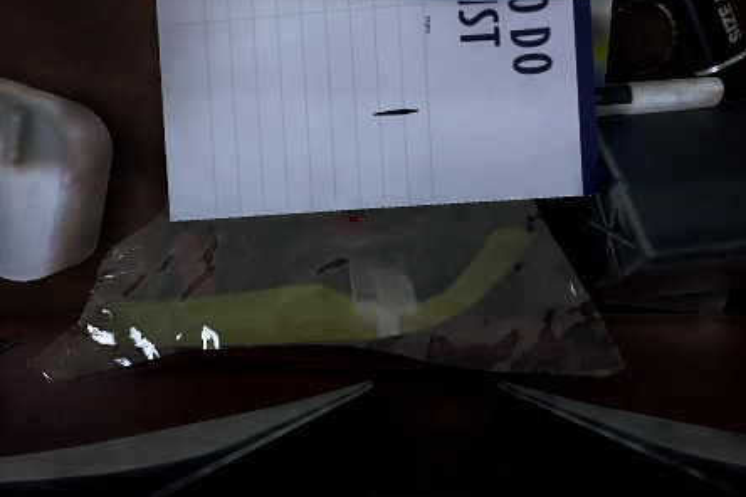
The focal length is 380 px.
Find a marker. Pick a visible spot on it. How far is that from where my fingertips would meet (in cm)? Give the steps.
Where the fingertips would meet: pixel (435, 399), depth ≈ 8.6 cm
Marker: pixel (699, 94), depth ≈ 11.3 cm
Forward = object depth − fingertip depth = 11.3 − 8.6 = 2.7 cm
Right of the fingertips ≈ 7.9 cm
Down from the fingertips ≈ -7.8 cm
Distance = √(forward² + right² + down²) = √(2.7² + 7.9² + (-7.8)²) = 11.4 cm
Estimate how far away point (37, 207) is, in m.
0.11
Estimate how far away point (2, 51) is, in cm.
12.1
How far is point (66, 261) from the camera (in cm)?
12.4
